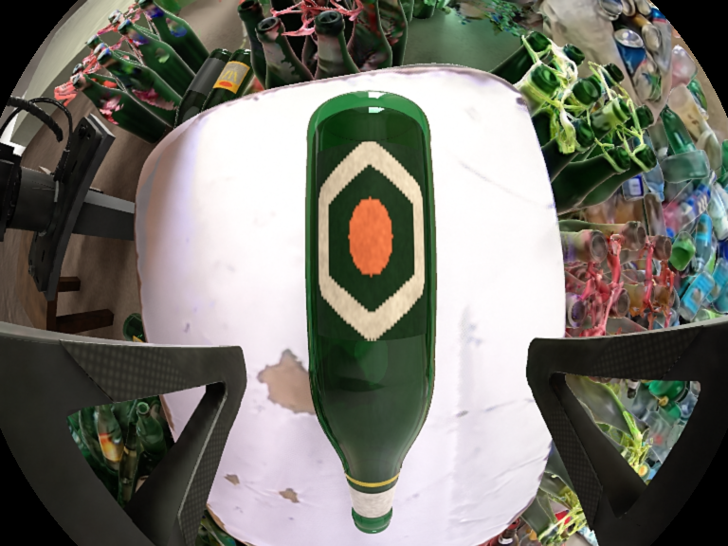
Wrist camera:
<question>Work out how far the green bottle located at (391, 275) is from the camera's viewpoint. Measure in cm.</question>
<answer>approximately 10.5 cm</answer>
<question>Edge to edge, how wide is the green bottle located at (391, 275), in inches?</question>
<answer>approximately 2.3 in</answer>
